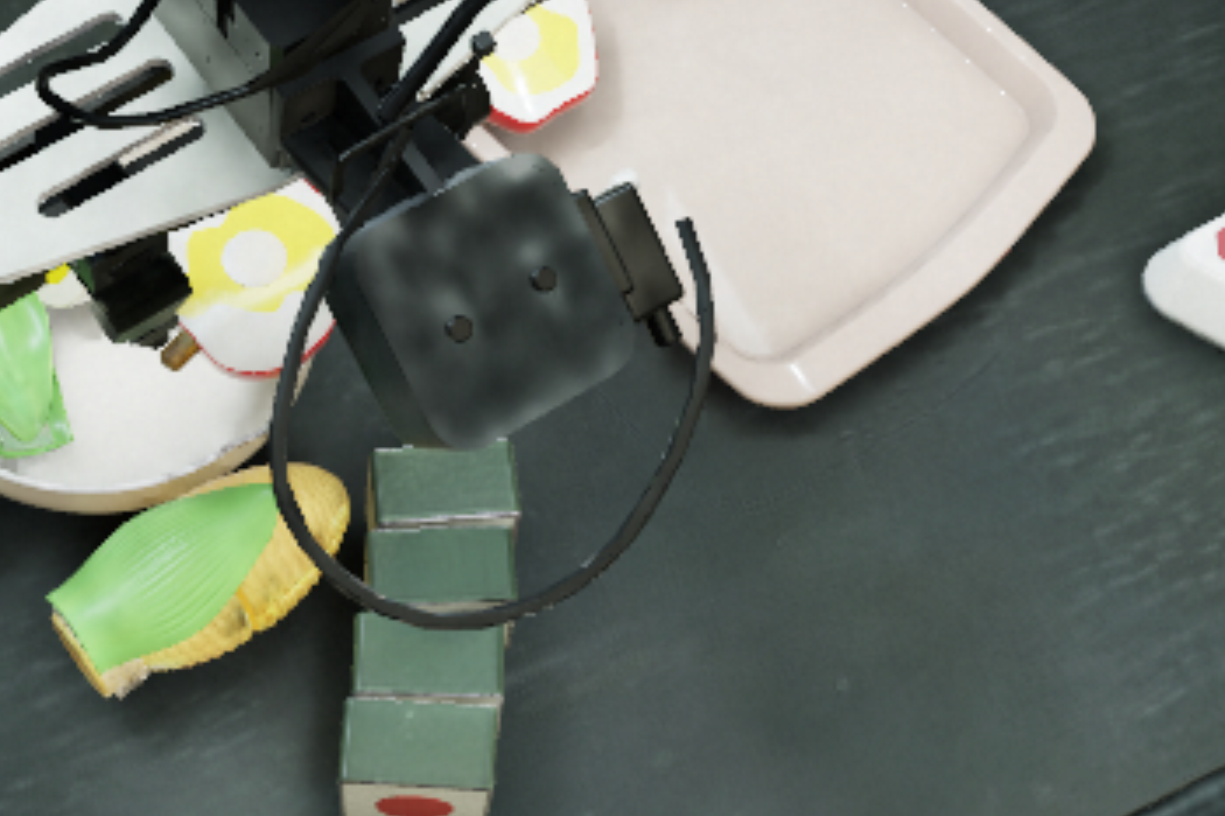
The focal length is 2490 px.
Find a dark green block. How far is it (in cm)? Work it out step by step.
Position in the image: (393, 765)
Opposite edges: (340, 758), (493, 767)
Size in pixels = √((493 − 340)² + (767 − 758)²) = 153 px
Real size ≈ 3.7 cm
Depth = focal length × real size / size in pixels = 2490 × 3.7 / 153 = 60.2 cm
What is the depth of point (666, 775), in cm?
64.4
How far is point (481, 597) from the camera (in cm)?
61.9
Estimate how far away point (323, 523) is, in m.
0.628
